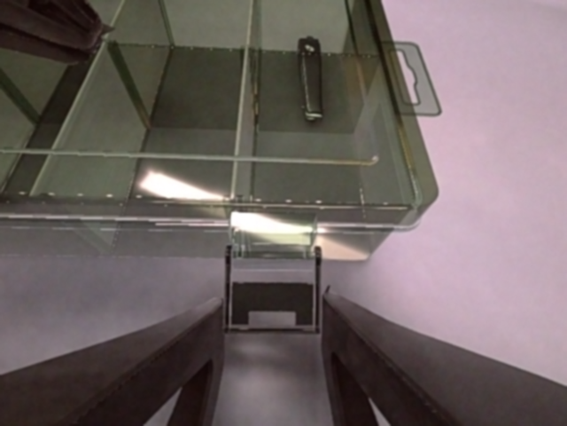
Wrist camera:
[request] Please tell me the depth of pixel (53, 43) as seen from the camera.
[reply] ~8.6 cm
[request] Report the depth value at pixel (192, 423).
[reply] ~6.7 cm
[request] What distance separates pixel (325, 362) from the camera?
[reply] ~8.2 cm
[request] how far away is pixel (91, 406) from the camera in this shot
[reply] ~3.0 cm
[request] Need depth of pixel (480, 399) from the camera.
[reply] ~2.9 cm
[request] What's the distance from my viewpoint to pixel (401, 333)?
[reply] ~5.0 cm
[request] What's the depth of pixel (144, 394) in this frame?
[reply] ~4.0 cm
